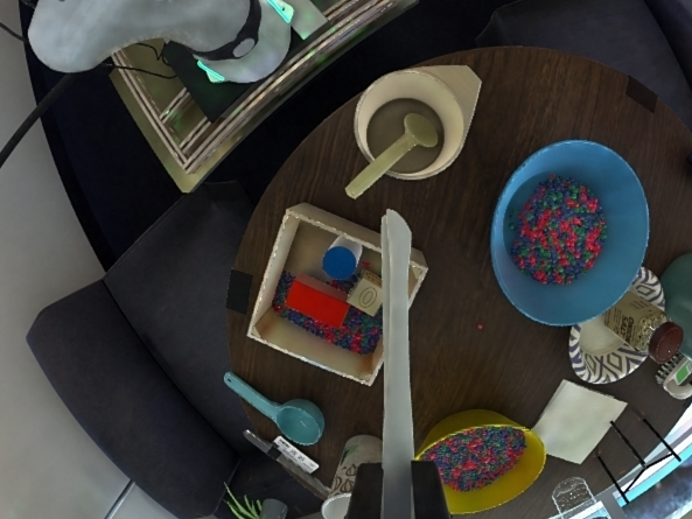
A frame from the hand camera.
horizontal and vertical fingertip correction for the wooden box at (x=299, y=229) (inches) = 4 to the left; 5 up
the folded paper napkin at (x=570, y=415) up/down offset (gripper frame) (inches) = 5 down
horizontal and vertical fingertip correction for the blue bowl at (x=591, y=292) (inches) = 8 to the right; 2 up
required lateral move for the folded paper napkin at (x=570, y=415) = right
